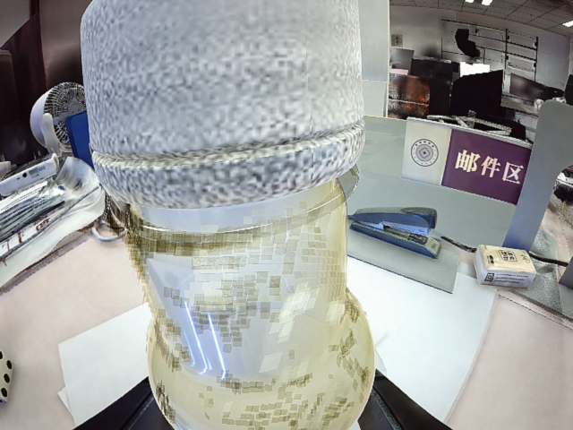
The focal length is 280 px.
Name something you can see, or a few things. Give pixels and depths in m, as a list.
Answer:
- flat grey plate (431,273): 0.314 m
- stapler (410,225): 0.348 m

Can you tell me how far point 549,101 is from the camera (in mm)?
207

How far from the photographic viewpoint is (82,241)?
16.30 inches

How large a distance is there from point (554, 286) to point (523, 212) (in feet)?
0.387

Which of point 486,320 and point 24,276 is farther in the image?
point 24,276

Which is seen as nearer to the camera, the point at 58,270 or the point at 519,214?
the point at 519,214

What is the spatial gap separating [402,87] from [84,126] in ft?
5.052

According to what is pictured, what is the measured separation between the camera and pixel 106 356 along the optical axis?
22.5 centimetres

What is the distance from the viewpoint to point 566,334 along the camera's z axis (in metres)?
0.193

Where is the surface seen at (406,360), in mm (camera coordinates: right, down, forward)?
(109, 133, 220)

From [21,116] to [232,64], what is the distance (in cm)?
141.7

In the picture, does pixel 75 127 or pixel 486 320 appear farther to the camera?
pixel 75 127

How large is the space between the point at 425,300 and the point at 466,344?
7.1cm

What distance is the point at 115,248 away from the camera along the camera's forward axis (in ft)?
1.295

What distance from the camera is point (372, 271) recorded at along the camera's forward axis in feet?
1.082

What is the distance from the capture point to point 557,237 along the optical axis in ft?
1.139

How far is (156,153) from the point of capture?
0.024 m

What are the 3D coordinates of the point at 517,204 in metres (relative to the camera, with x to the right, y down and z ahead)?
(0.301, -0.013, 0.282)
